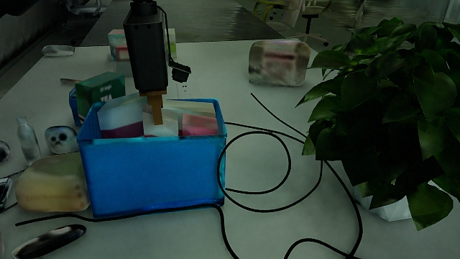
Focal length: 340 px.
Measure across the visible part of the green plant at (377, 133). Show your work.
True size ≈ 35.4 cm
Opposite edges: (377, 26), (377, 215)
Size in the image = 215 - 26 = 189 px
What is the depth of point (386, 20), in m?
0.633
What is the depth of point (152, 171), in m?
0.565
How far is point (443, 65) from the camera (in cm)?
43.7
